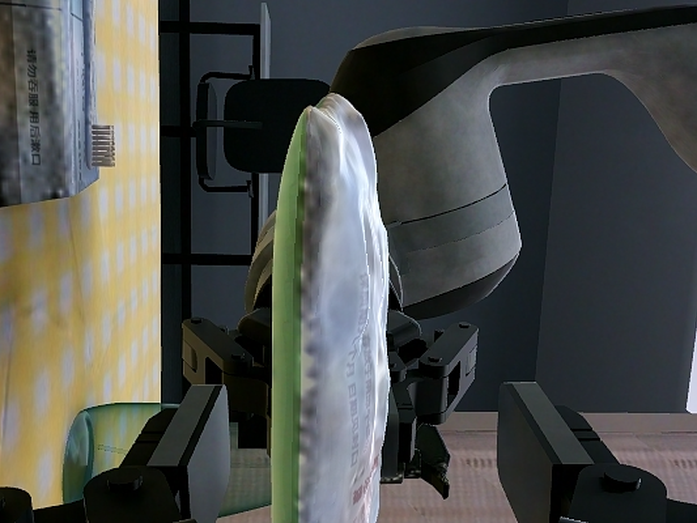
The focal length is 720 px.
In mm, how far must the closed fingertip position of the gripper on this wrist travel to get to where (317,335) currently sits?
29

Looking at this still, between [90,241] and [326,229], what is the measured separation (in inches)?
18.18

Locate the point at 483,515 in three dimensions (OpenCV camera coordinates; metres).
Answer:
(0.183, 0.346, 0.991)

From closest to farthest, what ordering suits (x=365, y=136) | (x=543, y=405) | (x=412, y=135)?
1. (x=543, y=405)
2. (x=365, y=136)
3. (x=412, y=135)

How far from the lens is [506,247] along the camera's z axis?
465 mm

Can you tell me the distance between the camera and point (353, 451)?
0.185 m

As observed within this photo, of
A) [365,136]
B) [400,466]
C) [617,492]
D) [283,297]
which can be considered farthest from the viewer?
[400,466]

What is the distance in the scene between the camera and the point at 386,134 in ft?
1.441

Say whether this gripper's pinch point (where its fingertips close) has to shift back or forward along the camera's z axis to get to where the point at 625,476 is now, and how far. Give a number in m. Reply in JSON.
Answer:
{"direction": "back", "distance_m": 0.045}

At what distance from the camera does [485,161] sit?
45.2 centimetres

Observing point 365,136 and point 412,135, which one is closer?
point 365,136

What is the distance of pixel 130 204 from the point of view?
0.717 m

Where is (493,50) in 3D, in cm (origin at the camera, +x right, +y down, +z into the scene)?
(8.8, -12.8, 44.2)

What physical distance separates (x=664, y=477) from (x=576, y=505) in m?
1.075

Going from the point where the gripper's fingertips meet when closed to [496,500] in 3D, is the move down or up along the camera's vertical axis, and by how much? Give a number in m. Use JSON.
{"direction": "down", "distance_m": 0.294}

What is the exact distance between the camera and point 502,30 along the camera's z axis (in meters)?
0.445

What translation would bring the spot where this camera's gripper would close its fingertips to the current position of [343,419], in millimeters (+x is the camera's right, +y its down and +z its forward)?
(-4, 4, 29)

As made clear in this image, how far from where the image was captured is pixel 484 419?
42.23 inches

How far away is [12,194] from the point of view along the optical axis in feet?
1.265

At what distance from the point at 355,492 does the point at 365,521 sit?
0.025 metres

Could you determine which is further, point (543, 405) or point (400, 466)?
point (400, 466)

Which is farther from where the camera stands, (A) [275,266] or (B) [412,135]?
(B) [412,135]

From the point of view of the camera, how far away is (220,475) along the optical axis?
5.63 inches

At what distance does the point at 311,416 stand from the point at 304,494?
20mm

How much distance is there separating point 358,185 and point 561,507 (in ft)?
0.300

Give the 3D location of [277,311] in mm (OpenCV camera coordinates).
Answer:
(-17, 12, 178)
